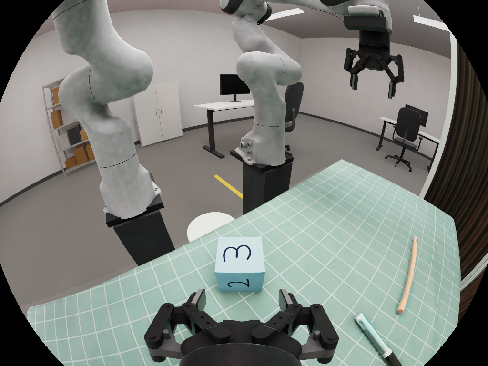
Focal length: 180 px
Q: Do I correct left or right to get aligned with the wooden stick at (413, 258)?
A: The answer is right.
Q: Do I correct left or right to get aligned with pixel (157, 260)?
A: The answer is left.
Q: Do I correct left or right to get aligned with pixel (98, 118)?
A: The answer is left.
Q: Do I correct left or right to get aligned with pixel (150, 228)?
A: The answer is left.
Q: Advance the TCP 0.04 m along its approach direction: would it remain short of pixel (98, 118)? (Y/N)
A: Y
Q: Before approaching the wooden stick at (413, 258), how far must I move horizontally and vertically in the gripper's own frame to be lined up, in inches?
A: Move 15.1 in to the right and 1.2 in down.
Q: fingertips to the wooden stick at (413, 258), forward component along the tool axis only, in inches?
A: Around 2.5 in to go.
